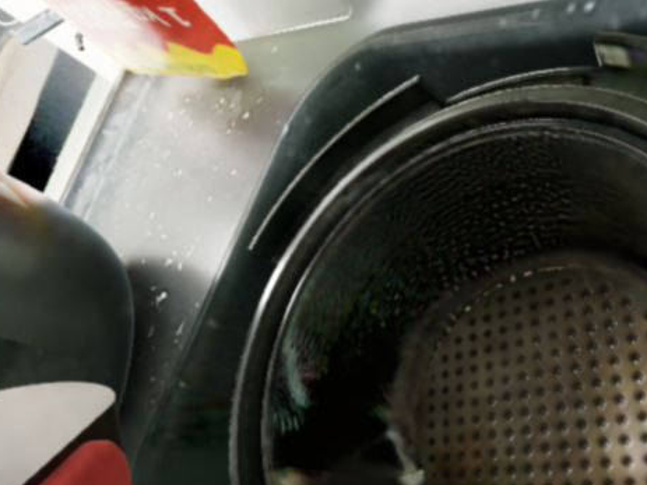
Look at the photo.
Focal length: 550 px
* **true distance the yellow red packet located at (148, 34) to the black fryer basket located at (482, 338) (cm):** 28.4
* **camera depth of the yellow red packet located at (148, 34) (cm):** 39.8
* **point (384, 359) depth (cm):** 31.3
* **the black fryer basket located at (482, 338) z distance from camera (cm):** 29.5
